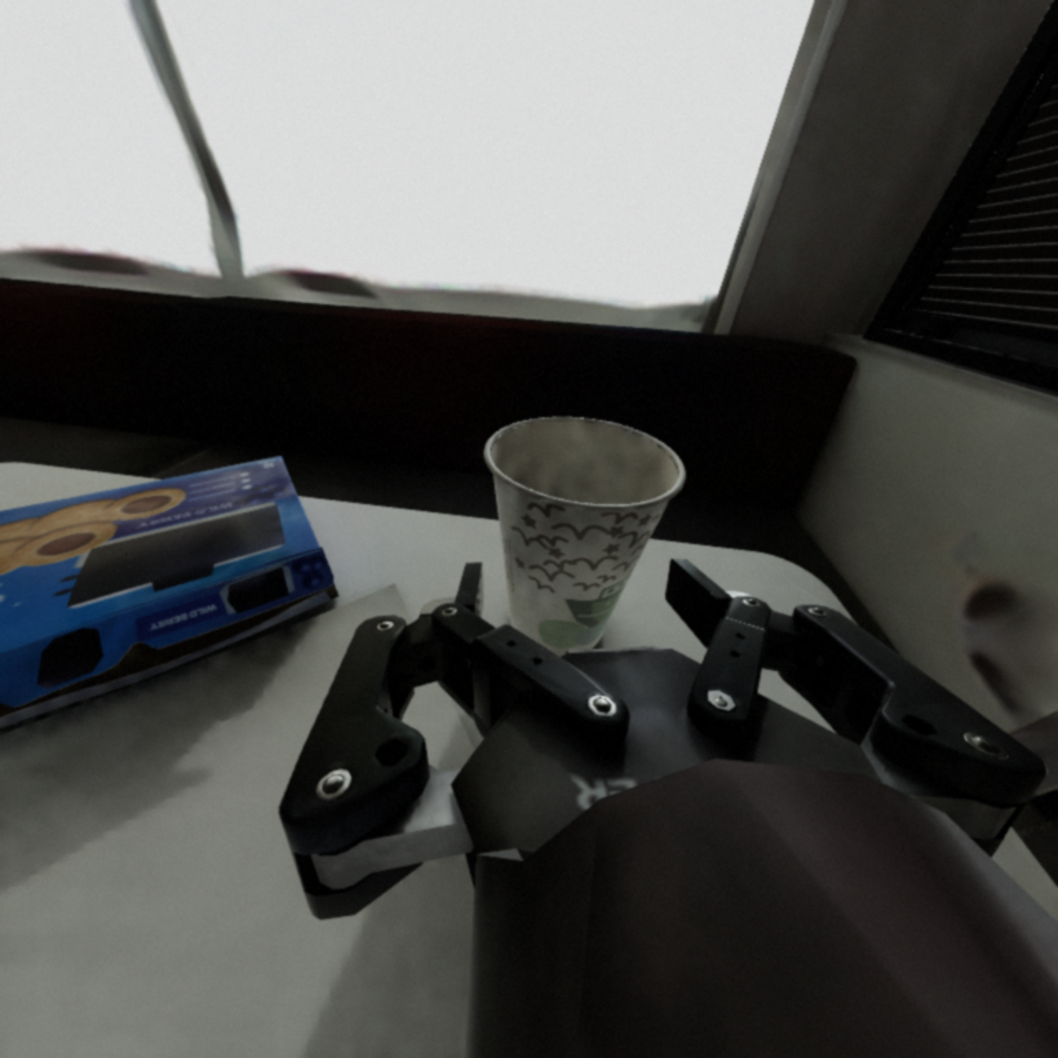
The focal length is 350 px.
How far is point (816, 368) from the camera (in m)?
0.703
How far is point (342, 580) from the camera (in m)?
0.241
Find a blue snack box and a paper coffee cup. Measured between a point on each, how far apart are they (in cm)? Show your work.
Blue snack box: at (230, 540), depth ≈ 20.5 cm
Paper coffee cup: at (575, 579), depth ≈ 15.3 cm
Gap across the image ≈ 19.4 cm
Depth gap = 20.5 − 15.3 = 5.2 cm
Distance = √(gap across the image² + depth gap²) = √(19.4² + 5.2²) = 20.1 cm
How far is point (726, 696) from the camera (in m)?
0.075
